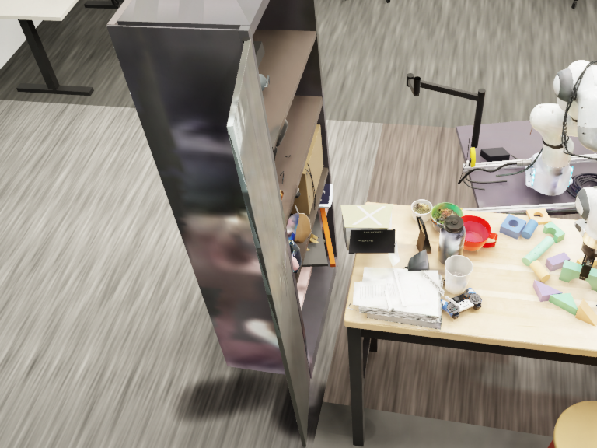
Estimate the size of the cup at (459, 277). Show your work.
Real size ~ 14.1 cm
Edges: (459, 255), (459, 293)
Apparent size = 293 - 255 = 38 px
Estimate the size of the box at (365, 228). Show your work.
Real size ~ 19.0 cm
Edges: (342, 229), (391, 228)
Apparent size = sqrt((391 - 342)**2 + (229 - 228)**2) = 49 px
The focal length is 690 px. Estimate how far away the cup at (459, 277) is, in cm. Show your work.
Depth = focal length * real size / apparent size = 690 * 14.1 / 38 = 256.0 cm
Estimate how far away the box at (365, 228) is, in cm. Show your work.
Depth = focal length * real size / apparent size = 690 * 19.0 / 49 = 267.6 cm
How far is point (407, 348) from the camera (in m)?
3.589
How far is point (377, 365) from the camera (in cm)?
353.8
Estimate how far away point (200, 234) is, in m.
2.790
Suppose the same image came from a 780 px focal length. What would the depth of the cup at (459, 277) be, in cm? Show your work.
Depth = focal length * real size / apparent size = 780 * 14.1 / 38 = 289.4 cm
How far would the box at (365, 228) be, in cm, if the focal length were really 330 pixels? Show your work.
Depth = focal length * real size / apparent size = 330 * 19.0 / 49 = 128.0 cm
